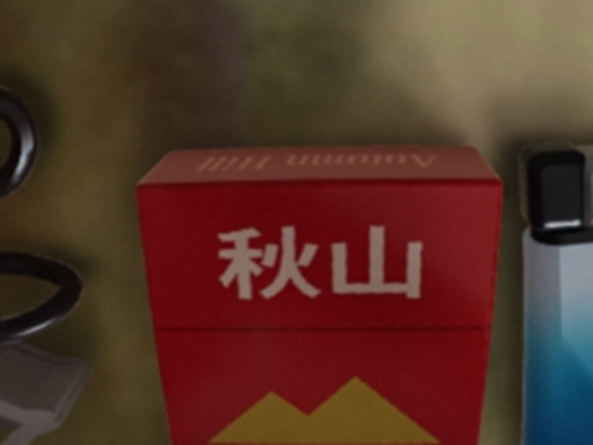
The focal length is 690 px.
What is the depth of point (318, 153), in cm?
11.4
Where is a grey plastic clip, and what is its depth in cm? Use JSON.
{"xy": [12, 383], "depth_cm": 12.8}
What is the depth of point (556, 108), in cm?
11.5
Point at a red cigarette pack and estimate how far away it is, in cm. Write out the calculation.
Location: (378, 396)
Opposite edges: (158, 366), (486, 366)
Apparent size = 486 - 158 = 328 px
Actual size ~ 5.4 cm
Distance = focal length * actual size / apparent size = 690 * 5.4 / 328 = 11.4 cm
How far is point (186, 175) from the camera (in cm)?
10.4
